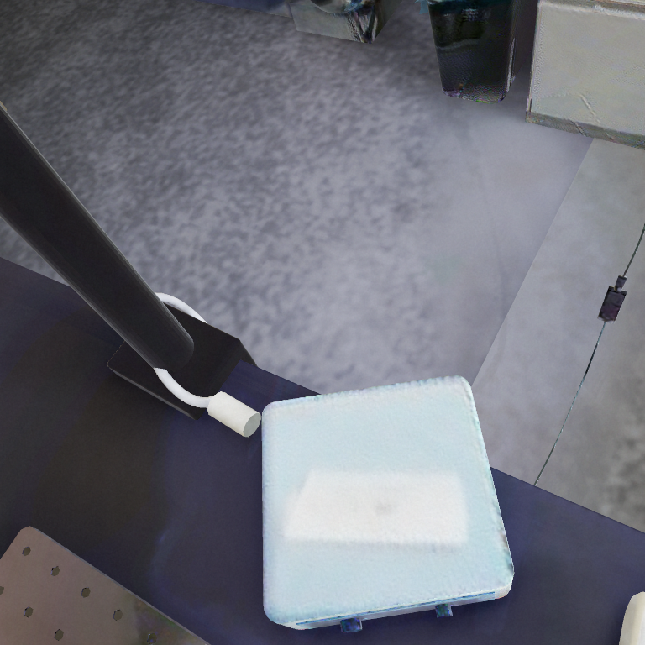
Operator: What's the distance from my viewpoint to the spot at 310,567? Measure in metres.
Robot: 0.313
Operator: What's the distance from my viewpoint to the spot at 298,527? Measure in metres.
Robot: 0.324
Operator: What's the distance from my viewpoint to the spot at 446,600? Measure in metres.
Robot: 0.301
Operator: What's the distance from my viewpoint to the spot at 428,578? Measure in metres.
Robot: 0.299
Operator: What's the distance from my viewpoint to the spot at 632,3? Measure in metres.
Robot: 1.146
